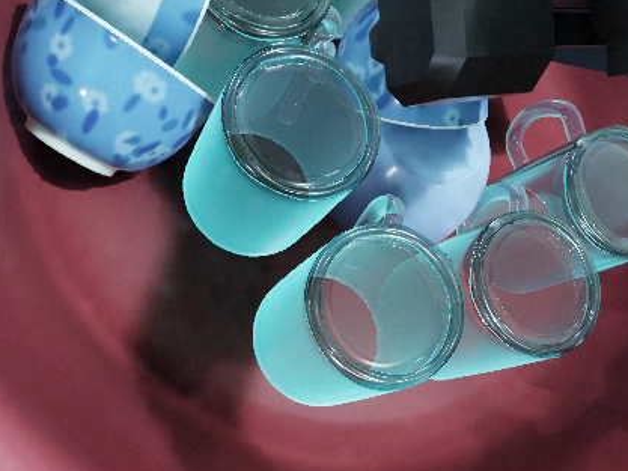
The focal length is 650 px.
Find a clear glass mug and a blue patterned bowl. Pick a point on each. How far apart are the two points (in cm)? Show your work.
Clear glass mug: pixel (377, 327), depth ≈ 22.7 cm
Blue patterned bowl: pixel (121, 95), depth ≈ 23.0 cm
Gap in the image plane ≈ 12.3 cm
Depth gap = 23.0 - 22.7 = 0.3 cm
Distance = √(gap in the image plane² + depth gap²) = √(12.3² + 0.3²) = 12.3 cm
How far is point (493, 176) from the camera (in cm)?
36.6
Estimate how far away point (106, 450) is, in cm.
16.3
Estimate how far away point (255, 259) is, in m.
0.31
